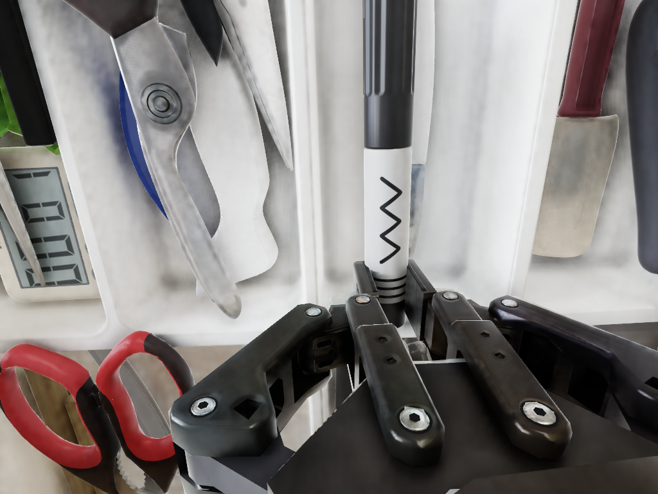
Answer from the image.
d(the red handled scissors at 101,399, the black handled scissors at 155,77):
14.8 centimeters
sensor-to-surface at 30,119 distance:
13.4 centimeters
the black-and-white marker at 386,186 or the surface at 205,166 farther away:
the surface at 205,166
camera range to the black handled scissors at 155,77:
13.2 centimeters
the black-and-white marker at 386,186 → the surface at 349,345 length:
6.3 centimeters
more remote of the surface at 349,345 and the surface at 465,228:
the surface at 465,228
the red handled scissors at 101,399 depth from viewpoint:
17.2 centimeters
